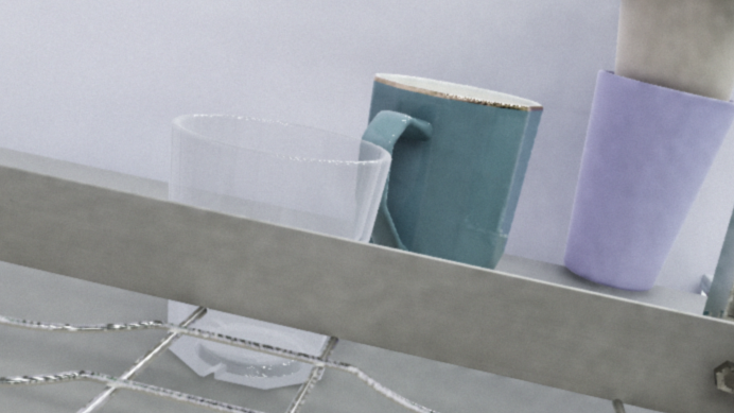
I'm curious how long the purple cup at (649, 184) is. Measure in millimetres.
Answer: Estimated 128 millimeters.
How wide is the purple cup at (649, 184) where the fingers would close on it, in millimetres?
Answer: roughly 73 millimeters
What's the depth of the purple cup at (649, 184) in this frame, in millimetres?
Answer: Depth: 514 millimeters.
